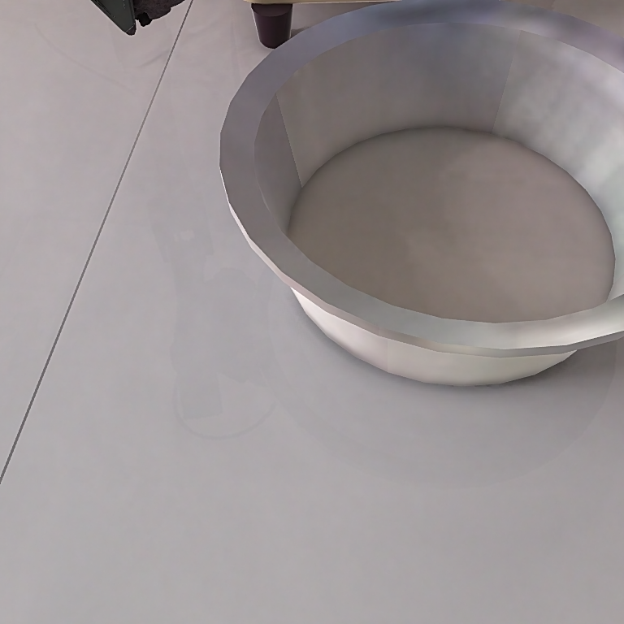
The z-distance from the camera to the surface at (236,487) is 0.46 m.
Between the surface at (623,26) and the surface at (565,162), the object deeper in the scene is the surface at (623,26).
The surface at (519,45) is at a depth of 0.58 m.
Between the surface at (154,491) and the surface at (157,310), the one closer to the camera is the surface at (154,491).
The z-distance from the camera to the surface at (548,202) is 0.59 m.
